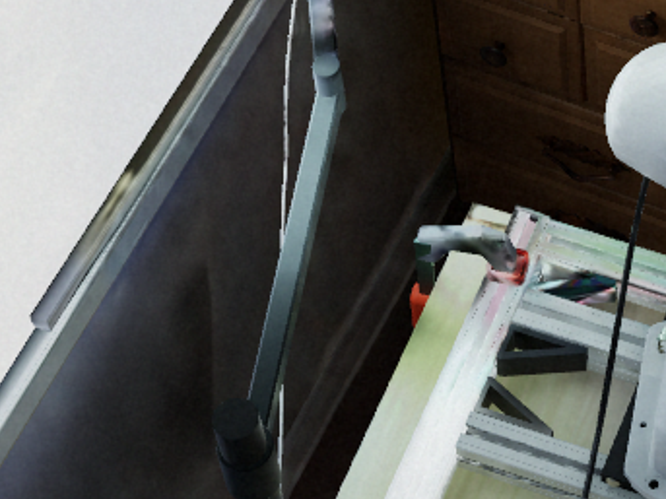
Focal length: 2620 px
distance camera to the surface at 501,10	2.75 meters
distance camera to the surface at 282,296	1.98 meters
distance camera to the surface at 540,39	2.75 meters
distance camera to the surface at 472,39	2.81 meters
